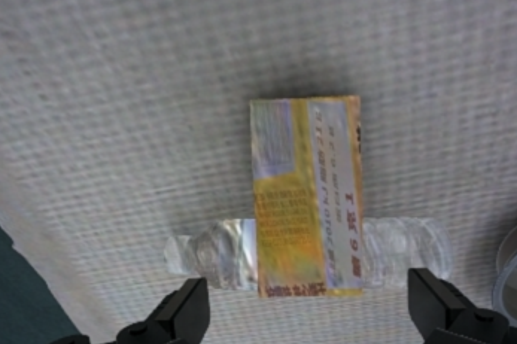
**What tool-frame translation puts the tip on the yellow box at pixel 289,198?**
0.010 m left, 0.027 m up, 0.075 m forward

**Determine the left-right offset of the spot at pixel 234,191 from the fingertips.**
0.057 m left

**What is the depth gap between the gripper fingertips and the spot at pixel 251,191, along the approach direction only?**
0.130 m

**need to line up on the spot at pixel 251,191, how much each way**
0.044 m left, 0.024 m up

**wrist camera vertical offset from the gripper axis to the spot at pixel 234,191**
0.024 m up

